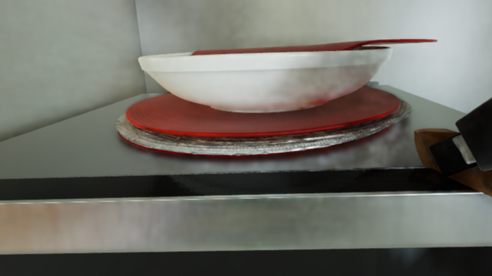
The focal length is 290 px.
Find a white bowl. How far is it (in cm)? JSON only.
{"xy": [203, 75], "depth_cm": 27.0}
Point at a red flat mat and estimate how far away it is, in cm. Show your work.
Location: (379, 102)
Endpoints: (126, 118), (398, 108)
Apparent size = √((398 - 126)² + (118 - 108)²) = 272 px
True size ≈ 30.9 cm
Depth = focal length · true size / apparent size = 290 · 30.9 / 272 = 32.9 cm
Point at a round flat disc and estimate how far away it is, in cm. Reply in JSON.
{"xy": [140, 138], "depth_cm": 28.4}
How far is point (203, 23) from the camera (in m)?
0.68
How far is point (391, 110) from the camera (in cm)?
31.5
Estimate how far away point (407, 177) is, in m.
0.20
